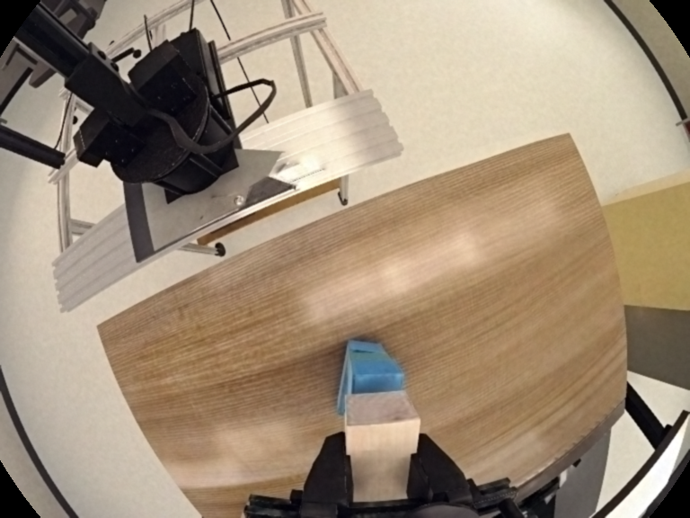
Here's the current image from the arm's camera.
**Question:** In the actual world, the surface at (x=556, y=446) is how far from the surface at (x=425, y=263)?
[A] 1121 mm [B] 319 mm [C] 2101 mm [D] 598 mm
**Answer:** [B]

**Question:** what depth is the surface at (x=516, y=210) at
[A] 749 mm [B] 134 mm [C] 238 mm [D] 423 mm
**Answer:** [C]

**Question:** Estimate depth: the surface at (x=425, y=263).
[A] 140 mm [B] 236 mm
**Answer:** [B]

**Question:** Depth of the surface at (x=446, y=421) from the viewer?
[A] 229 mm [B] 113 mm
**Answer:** [A]

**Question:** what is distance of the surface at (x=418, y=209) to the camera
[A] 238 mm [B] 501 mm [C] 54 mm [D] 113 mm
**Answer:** [A]

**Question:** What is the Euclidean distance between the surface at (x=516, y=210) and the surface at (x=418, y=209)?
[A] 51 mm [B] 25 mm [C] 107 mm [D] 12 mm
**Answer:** [C]

